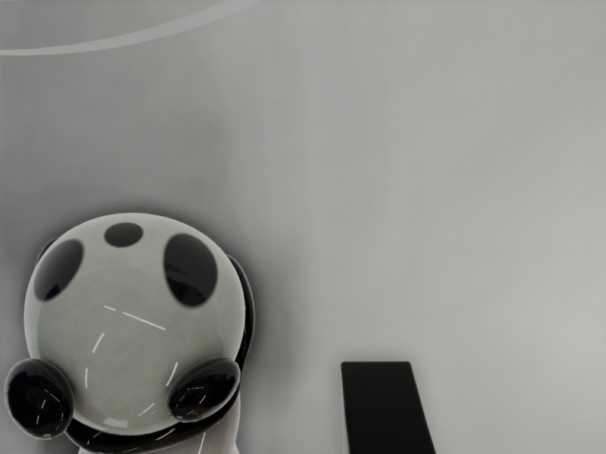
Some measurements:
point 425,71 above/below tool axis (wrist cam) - Up 4 centimeters
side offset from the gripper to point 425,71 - Right 3 centimeters
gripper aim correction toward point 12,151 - Left 1 centimeter and up 3 centimeters
